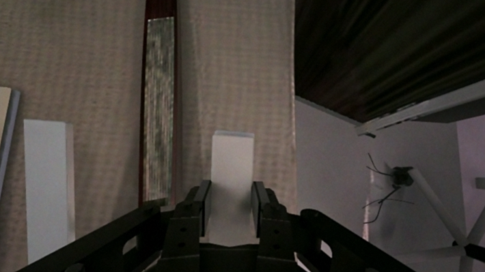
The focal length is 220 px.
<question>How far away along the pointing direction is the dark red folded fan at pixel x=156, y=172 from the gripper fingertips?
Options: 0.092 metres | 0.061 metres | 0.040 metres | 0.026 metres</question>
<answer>0.040 metres</answer>
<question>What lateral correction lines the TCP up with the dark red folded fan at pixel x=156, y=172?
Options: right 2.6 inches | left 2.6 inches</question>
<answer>left 2.6 inches</answer>
